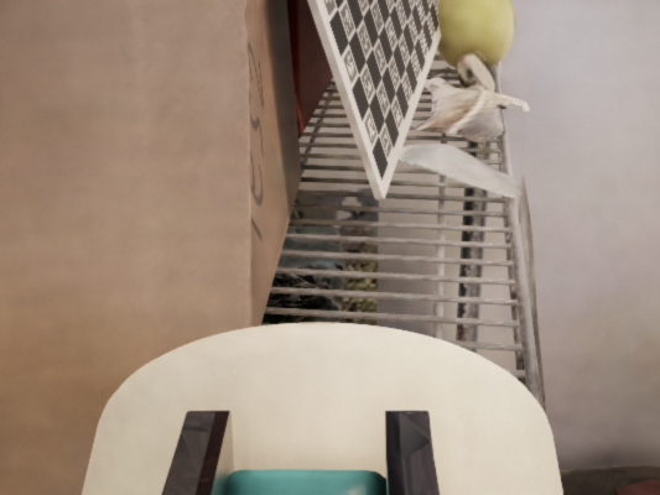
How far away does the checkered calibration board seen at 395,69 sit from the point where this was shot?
Looking through the camera, the checkered calibration board seen at 395,69 is about 22.1 inches away.
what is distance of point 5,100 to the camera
The image puts point 5,100 at a depth of 11.4 inches.
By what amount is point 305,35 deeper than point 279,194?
Depth-wise, point 305,35 exceeds point 279,194 by 5.2 inches.
